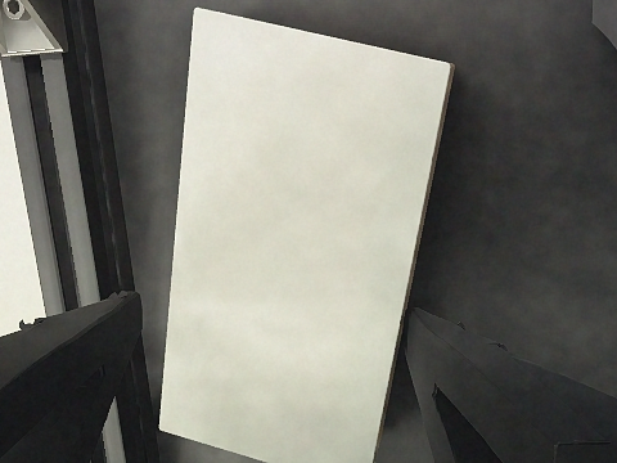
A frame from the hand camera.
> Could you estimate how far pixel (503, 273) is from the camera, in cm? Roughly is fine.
I'd estimate 18 centimeters.
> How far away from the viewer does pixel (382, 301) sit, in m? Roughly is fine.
0.16 meters or so.
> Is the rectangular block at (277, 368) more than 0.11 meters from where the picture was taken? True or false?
true
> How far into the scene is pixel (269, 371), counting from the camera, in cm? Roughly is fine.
Roughly 17 centimeters.
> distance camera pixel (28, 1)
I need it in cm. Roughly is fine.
15 centimeters or so.
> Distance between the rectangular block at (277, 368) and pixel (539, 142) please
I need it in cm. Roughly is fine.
Approximately 9 centimeters.
